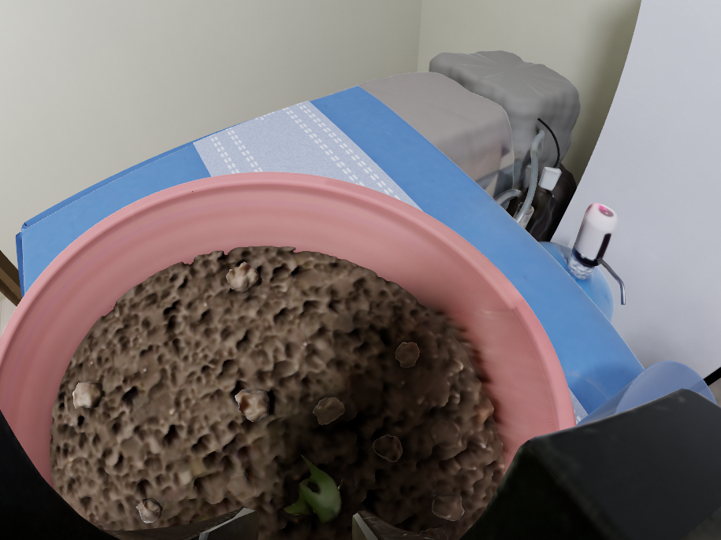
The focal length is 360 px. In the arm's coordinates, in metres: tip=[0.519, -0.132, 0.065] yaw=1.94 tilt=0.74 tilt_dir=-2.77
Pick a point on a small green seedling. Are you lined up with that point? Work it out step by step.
Small green seedling: at (305, 504)
Where the gripper would land if lowered straight down: (307, 493)
Gap right in the picture: about -0.001 m
Gap up in the picture: about -0.006 m
Picture right, in the arm's axes = (cos(yaw), sin(yaw)) = (cos(1.94), sin(1.94)) = (-0.361, 0.933)
Picture up, in the arm's axes = (-sin(yaw), cos(yaw)) = (-0.933, -0.361)
Move = gap right * picture right + gap up * picture up = -0.001 * (-0.361, 0.933) + (-0.006) * (-0.933, -0.361) = (0.006, 0.001) m
Goal = tip + move = (0.519, -0.132) + (0.006, 0.001) = (0.525, -0.131) m
Length of the move = sqrt(0.006^2 + 0.001^2) = 0.006 m
Lined up (within 0.02 m)? 0.006 < 0.02, so yes
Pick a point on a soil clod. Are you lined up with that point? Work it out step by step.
Soil clod: at (254, 408)
Where the gripper would land if lowered straight down: (307, 493)
Gap right in the picture: about -0.028 m
Gap up in the picture: about 0.044 m
Picture right, in the arm's axes = (cos(yaw), sin(yaw)) = (cos(1.94), sin(1.94)) = (-0.361, 0.933)
Picture up, in the arm's axes = (-sin(yaw), cos(yaw)) = (-0.933, -0.361)
Move = gap right * picture right + gap up * picture up = -0.028 * (-0.361, 0.933) + 0.044 * (-0.933, -0.361) = (-0.031, -0.042) m
Goal = tip + move = (0.519, -0.132) + (-0.031, -0.042) = (0.488, -0.174) m
Length of the move = sqrt((-0.031)^2 + (-0.042)^2) = 0.052 m
Lined up (within 0.02 m)? 0.052 >= 0.02, so no
